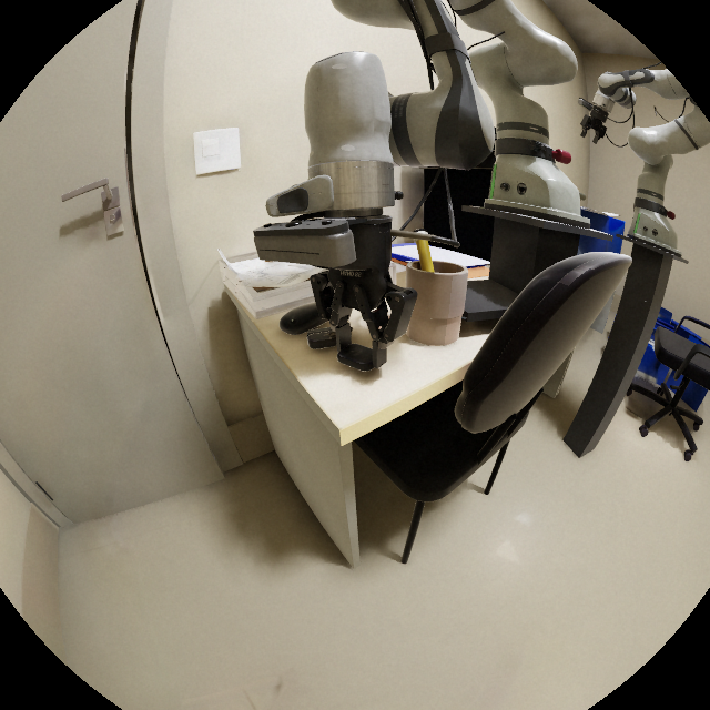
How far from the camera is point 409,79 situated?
0.772 meters

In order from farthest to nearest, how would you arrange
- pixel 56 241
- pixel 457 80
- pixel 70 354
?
pixel 70 354
pixel 56 241
pixel 457 80

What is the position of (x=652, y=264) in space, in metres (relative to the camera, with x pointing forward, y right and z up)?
(0.562, 0.970, 0.294)

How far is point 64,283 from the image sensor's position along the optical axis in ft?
1.584

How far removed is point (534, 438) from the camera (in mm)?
1140

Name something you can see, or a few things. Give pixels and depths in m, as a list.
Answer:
- black office chair [673, 348]: 0.852 m
- black key fob [363, 354]: 0.368 m

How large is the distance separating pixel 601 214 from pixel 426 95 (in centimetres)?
117.5

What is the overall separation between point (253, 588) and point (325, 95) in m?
1.105

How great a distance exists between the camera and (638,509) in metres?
0.683

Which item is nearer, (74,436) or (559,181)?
(559,181)

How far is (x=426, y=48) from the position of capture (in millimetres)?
182

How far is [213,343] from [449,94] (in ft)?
2.905

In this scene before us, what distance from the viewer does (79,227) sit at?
1.490 feet

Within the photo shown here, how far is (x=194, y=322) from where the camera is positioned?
0.795m

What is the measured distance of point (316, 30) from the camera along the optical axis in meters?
0.521

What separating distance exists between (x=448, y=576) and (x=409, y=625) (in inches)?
7.85

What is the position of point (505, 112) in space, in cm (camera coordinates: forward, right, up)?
(36.2, 28.2, 45.5)

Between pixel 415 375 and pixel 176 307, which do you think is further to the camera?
pixel 176 307
